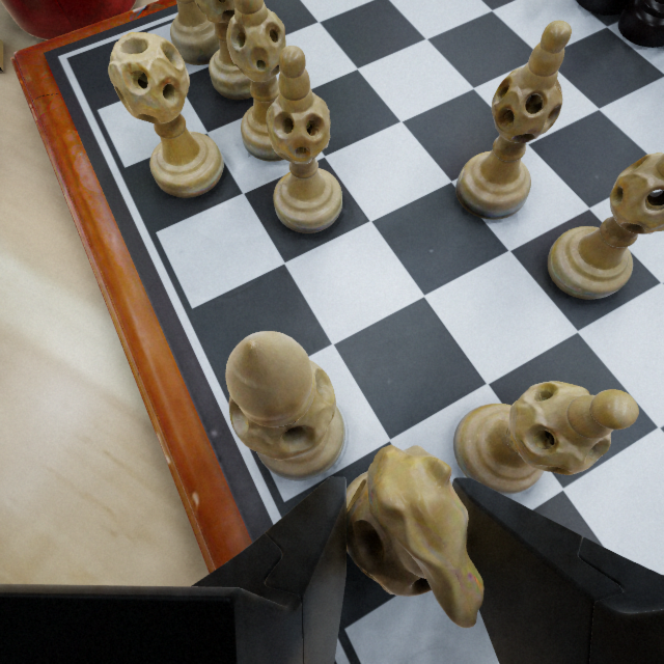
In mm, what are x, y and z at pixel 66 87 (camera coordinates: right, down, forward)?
(-129, -119, 212)

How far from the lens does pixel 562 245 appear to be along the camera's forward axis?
0.16m

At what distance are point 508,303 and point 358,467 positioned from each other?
0.270 feet

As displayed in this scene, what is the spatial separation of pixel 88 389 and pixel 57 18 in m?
0.22

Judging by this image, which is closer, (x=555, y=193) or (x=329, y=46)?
(x=555, y=193)

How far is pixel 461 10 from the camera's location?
0.732 feet

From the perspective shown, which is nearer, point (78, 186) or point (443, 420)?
point (443, 420)

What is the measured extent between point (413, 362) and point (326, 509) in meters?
0.08

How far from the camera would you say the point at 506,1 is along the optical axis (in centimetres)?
22.4

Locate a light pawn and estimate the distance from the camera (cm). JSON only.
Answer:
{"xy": [528, 108], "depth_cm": 14.4}

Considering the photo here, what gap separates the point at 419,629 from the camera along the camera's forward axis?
0.12m

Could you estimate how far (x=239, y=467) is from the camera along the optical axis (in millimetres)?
144

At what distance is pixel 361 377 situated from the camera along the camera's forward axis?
0.15 metres

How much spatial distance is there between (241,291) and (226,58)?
0.11 m

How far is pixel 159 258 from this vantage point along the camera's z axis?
0.17 metres

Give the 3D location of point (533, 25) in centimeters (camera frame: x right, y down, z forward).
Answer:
(10.1, -15.3, 21.7)

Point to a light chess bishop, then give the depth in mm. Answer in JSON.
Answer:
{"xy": [283, 407], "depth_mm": 76}

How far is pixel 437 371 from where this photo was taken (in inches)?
6.06

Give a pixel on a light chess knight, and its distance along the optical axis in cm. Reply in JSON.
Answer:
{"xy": [394, 496], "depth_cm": 5.6}

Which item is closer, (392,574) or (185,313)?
(392,574)
